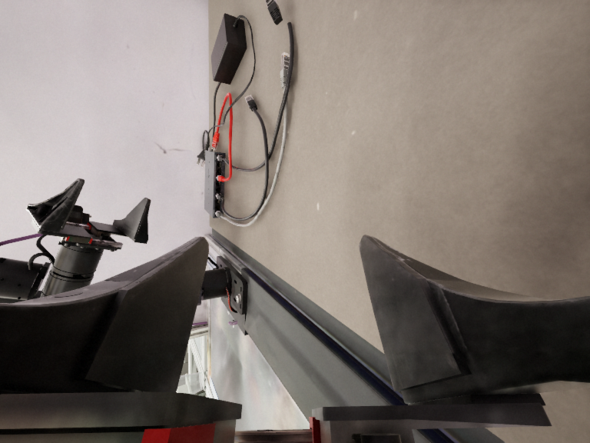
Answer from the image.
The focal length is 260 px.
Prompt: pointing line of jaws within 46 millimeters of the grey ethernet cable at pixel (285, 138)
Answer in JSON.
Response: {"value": false}

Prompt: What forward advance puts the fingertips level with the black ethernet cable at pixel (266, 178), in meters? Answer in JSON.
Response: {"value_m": 0.209}

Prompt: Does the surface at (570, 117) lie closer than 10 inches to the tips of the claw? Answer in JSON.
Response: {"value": true}

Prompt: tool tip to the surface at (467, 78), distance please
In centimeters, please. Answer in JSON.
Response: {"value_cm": 15.0}

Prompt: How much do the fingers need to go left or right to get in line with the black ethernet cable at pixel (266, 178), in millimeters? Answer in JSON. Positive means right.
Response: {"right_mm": -36}

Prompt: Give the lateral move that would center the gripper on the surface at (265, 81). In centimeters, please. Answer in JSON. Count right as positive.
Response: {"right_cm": -3.6}

